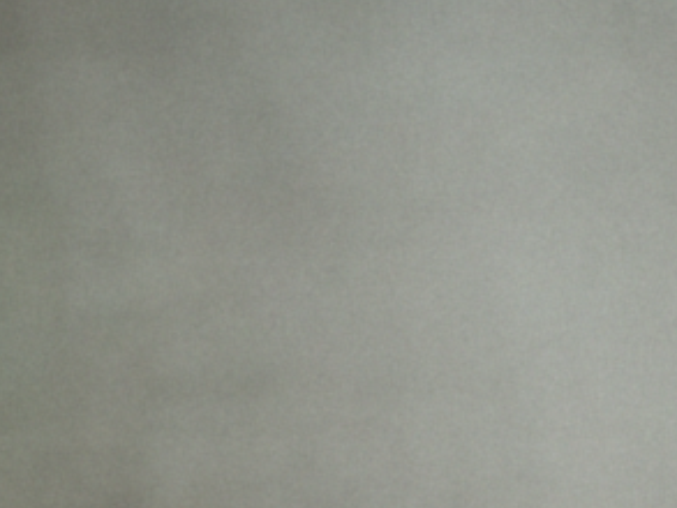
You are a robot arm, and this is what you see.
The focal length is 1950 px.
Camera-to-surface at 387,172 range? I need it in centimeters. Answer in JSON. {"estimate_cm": 17.0}
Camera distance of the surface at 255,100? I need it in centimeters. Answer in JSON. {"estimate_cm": 17.1}
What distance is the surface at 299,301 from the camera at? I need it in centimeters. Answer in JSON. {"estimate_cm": 16.4}
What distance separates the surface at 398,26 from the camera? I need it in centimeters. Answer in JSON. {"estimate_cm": 17.6}
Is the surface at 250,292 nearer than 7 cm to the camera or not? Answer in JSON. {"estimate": false}
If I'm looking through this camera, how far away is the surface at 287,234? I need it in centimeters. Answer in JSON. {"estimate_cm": 16.6}
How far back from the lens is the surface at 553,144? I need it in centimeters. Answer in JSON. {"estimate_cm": 17.4}
